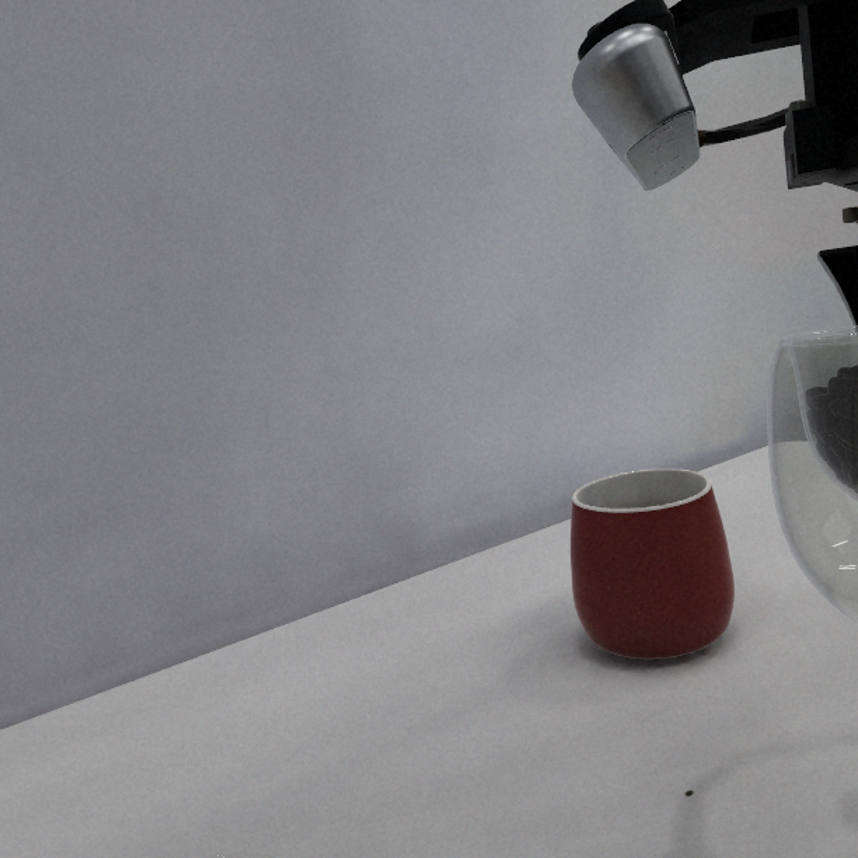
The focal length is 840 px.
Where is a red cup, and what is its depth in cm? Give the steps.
Position in the image: (632, 589)
Edge pixels: (572, 575), (728, 553)
Size in pixels = sqrt((728 - 572)^2 + (575 - 553)^2) = 158 px
Actual size ≈ 8.9 cm
Distance from the camera = focal length * actual size / size in pixels = 840 * 8.9 / 158 = 47.3 cm
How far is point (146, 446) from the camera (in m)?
0.55
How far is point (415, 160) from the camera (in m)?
0.65
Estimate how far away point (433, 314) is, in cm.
67.0
